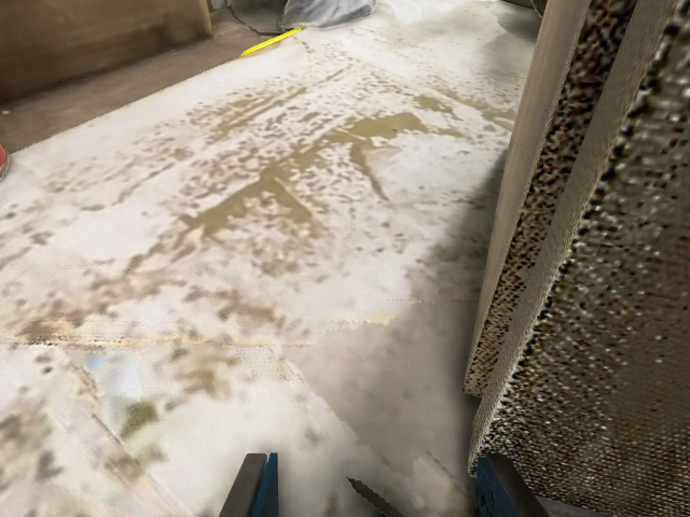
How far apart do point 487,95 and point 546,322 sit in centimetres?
27.8

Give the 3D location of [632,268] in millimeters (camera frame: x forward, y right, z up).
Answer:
(80, 48, -2)

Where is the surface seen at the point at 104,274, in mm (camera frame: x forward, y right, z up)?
(212, -106, -7)

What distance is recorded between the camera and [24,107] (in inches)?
13.35

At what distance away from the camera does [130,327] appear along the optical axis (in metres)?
0.192

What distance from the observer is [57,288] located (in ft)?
0.676

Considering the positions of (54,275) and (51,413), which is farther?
(54,275)

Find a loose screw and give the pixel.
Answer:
(384, 505)

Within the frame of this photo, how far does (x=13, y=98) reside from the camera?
0.342 meters

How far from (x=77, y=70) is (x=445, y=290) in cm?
33.0

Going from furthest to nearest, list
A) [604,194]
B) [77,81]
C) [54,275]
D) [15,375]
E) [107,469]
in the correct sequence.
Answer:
[77,81], [54,275], [15,375], [107,469], [604,194]

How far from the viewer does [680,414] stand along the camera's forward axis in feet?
0.337

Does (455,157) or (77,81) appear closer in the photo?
(455,157)

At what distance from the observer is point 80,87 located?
1.183ft

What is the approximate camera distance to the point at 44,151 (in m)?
0.279

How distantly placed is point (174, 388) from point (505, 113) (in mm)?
263

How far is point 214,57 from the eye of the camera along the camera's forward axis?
1.317 feet

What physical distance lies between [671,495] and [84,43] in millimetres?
426
